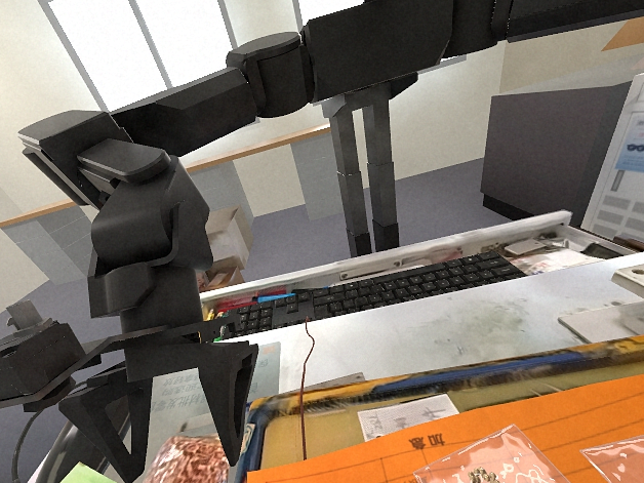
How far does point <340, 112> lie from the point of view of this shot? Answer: Approx. 63.2 cm
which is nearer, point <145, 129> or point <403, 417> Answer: Point <403, 417>
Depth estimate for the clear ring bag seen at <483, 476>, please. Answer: Approx. 9.5 cm
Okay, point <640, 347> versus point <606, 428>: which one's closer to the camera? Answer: Point <606, 428>
